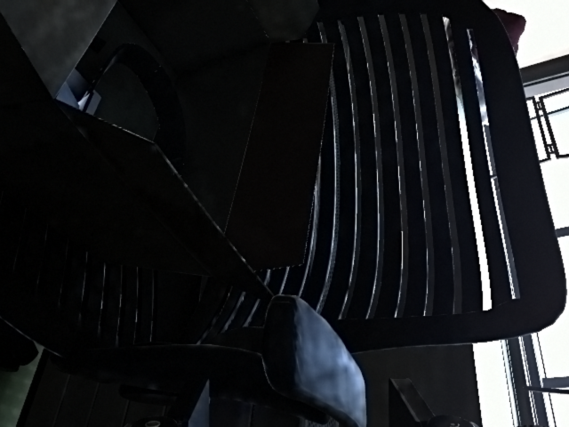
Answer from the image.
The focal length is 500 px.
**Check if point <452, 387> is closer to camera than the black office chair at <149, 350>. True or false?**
false

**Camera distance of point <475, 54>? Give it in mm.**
1138 millimetres

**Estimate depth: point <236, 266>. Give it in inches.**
14.8 inches

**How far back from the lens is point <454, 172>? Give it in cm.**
58.4 centimetres

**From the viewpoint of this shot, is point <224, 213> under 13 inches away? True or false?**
false

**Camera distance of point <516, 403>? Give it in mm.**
979 millimetres

